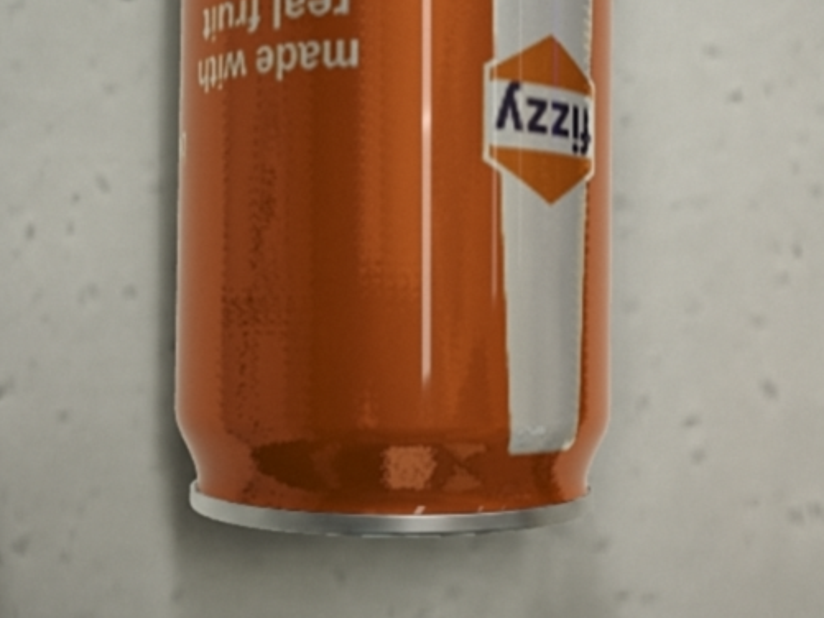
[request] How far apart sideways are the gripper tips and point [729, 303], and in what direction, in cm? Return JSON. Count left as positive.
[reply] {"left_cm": -4.6}
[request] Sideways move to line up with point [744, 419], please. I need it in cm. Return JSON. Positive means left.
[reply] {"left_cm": -4.8}
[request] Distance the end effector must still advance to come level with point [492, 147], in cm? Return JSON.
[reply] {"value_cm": 3.5}
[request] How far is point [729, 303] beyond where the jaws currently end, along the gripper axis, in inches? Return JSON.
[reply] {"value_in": 3.1}
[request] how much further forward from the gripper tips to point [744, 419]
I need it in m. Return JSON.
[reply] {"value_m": 0.070}
